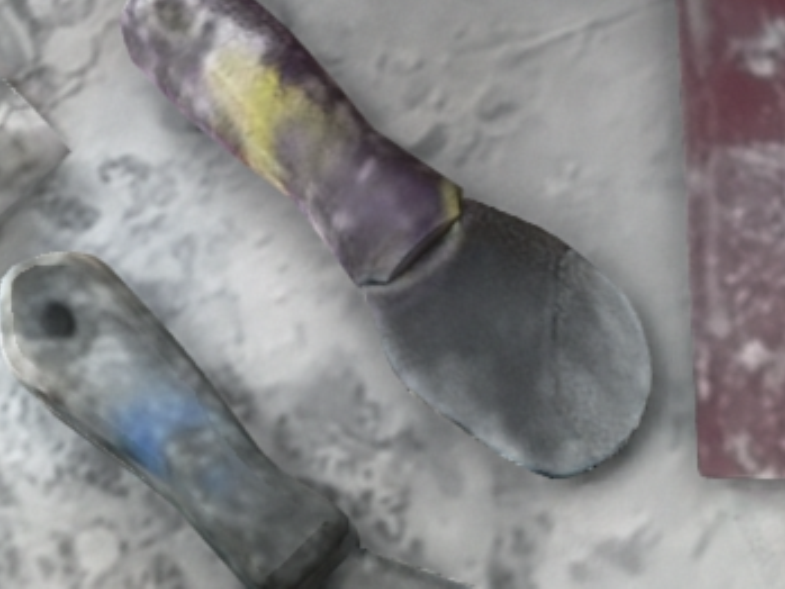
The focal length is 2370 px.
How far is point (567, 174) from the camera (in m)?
0.604
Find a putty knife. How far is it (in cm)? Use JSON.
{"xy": [61, 297], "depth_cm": 56.9}
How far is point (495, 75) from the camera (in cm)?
61.7
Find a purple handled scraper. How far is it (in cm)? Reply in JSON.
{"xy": [466, 304], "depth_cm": 57.9}
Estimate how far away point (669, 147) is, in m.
0.604
